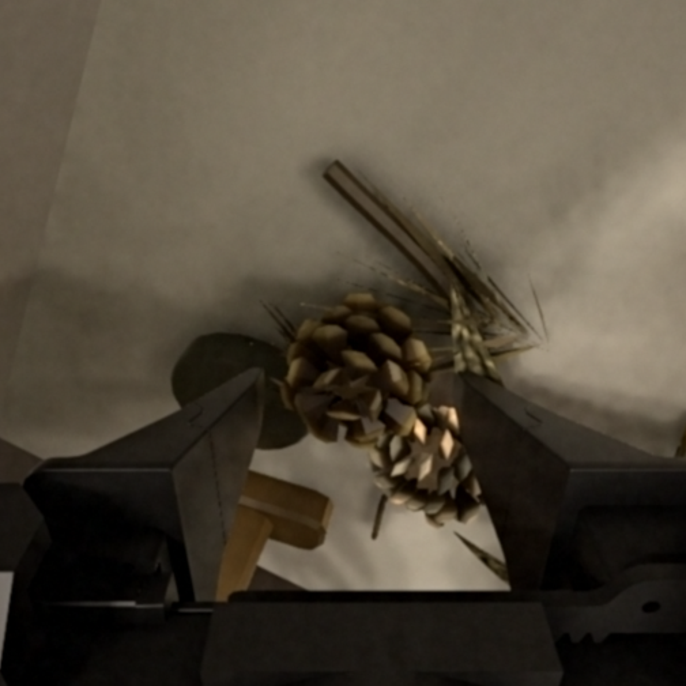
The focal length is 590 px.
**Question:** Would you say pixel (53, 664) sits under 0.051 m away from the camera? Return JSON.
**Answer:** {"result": false}

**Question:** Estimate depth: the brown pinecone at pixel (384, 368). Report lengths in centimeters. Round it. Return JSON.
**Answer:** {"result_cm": 17}

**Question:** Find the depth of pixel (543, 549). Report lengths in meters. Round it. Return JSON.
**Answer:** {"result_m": 0.12}

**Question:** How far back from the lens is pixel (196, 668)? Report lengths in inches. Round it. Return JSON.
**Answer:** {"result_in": 4}

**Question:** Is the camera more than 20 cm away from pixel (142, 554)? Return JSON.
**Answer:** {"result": false}

